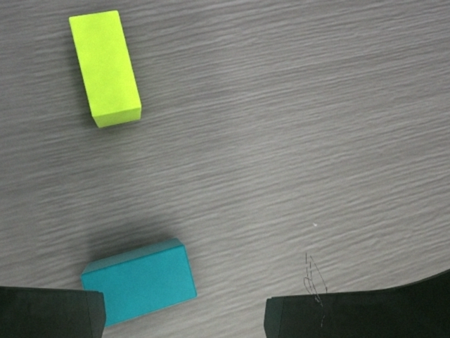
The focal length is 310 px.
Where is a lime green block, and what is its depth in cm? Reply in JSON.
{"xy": [114, 103], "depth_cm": 14.9}
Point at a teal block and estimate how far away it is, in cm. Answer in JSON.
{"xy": [159, 263], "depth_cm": 14.7}
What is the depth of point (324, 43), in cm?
20.1
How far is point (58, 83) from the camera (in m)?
0.17
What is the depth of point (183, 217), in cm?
17.7
